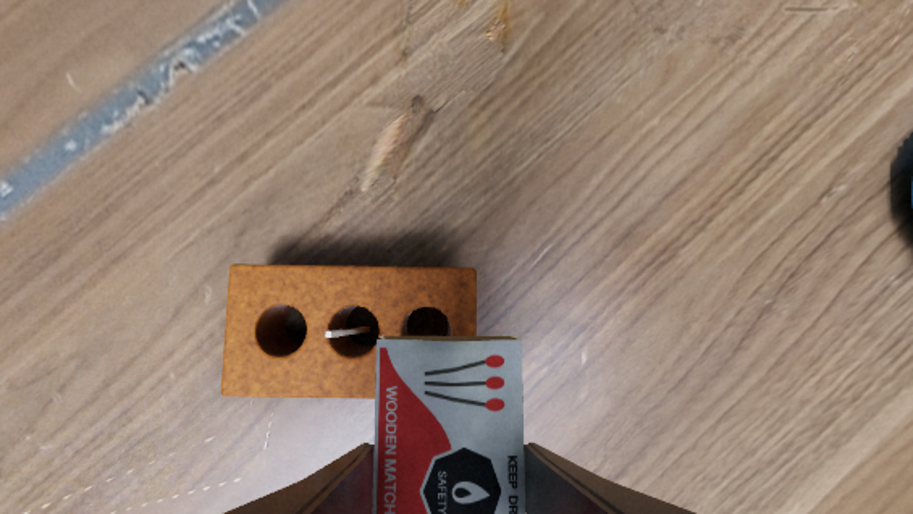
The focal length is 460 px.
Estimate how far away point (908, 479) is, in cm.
21.3
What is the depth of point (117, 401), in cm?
21.6
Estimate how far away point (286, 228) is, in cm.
22.7
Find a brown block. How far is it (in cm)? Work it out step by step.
Pixel: (343, 372)
Edges: (347, 397), (349, 265)
Size in pixels = √((349 − 347)² + (397 − 265)²) = 132 px
Real size ≈ 5.1 cm
Distance from the camera = focal length × real size / size in pixels = 460 × 5.1 / 132 = 17.8 cm
